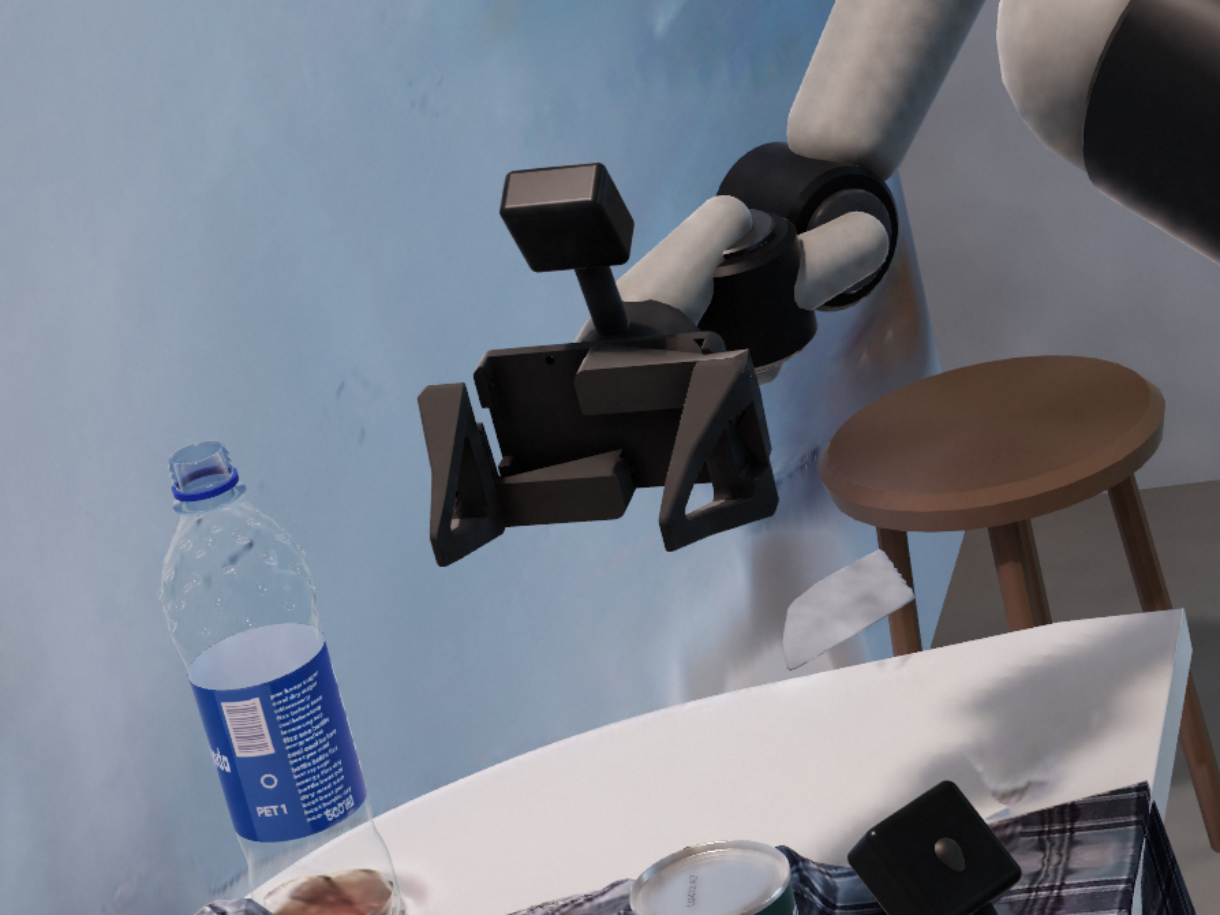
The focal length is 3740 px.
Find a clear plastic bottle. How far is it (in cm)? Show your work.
Location: (221, 631)
Edge pixels: (196, 706), (332, 668)
Span in pixels = √((332 − 196)² + (706 − 668)²) = 141 px
Physical span ≈ 6.1 cm
Distance = focal length × physical span ÷ span in pixels = 3740 × 6.1 ÷ 141 = 161.8 cm
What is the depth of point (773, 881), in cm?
151.4
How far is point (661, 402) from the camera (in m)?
1.458
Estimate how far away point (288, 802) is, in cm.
163.4
